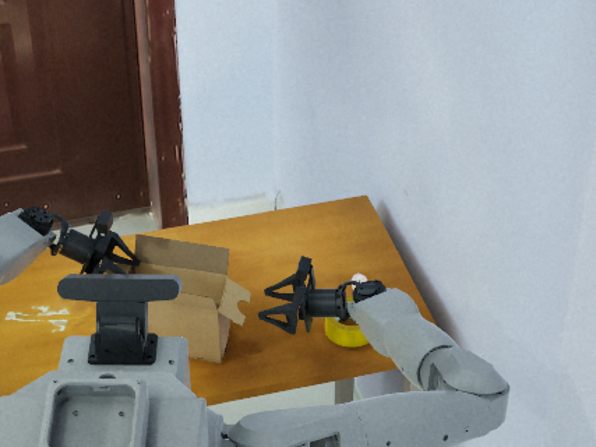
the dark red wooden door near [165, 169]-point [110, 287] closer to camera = point [110, 287]
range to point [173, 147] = 4.02 m
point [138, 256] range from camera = 2.69 m
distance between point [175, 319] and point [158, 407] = 0.88 m
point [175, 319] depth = 2.61 m
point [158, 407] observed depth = 1.73 m
